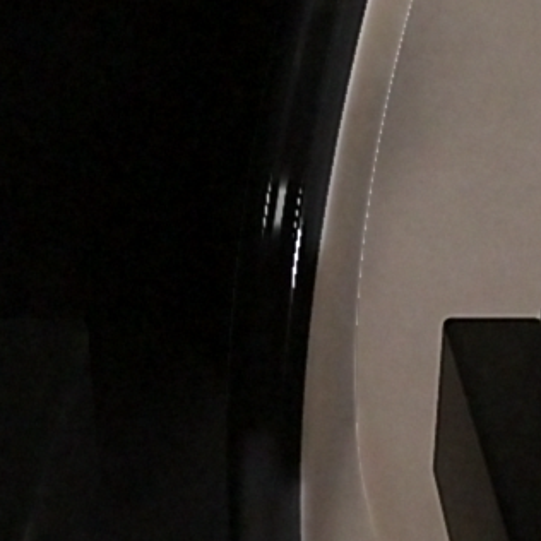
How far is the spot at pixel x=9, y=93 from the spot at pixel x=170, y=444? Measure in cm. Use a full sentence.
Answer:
Going straight from the spot at pixel x=9, y=93 to the spot at pixel x=170, y=444 covers 6.9 cm.
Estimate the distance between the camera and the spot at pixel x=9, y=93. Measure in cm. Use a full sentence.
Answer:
Seen from the camera, the spot at pixel x=9, y=93 lies at a depth of 13.8 cm.
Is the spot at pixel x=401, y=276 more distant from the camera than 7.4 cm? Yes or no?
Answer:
yes
